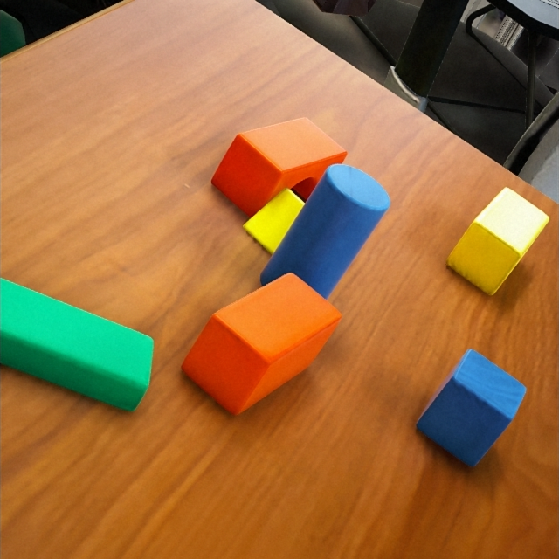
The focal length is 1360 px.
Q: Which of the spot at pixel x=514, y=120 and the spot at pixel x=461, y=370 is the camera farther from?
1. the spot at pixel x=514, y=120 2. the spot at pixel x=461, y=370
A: 1.
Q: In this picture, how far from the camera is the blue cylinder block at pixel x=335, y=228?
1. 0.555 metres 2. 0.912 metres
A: 1.
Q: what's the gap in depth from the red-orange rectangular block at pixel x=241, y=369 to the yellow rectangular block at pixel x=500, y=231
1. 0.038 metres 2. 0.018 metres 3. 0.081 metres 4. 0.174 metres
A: 4.
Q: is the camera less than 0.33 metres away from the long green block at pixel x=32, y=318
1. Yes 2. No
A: 2.
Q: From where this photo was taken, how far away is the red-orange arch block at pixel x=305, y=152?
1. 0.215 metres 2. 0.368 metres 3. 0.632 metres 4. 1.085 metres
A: 3.
